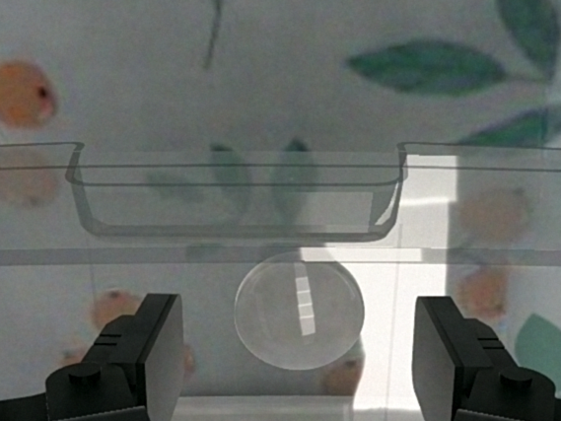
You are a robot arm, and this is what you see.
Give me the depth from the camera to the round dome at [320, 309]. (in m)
around 0.163 m

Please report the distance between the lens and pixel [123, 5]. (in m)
around 0.214 m

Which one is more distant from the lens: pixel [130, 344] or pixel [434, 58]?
pixel [434, 58]

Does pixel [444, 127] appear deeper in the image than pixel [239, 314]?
yes

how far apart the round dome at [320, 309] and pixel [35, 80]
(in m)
around 0.120 m

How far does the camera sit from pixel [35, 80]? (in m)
around 0.223 m

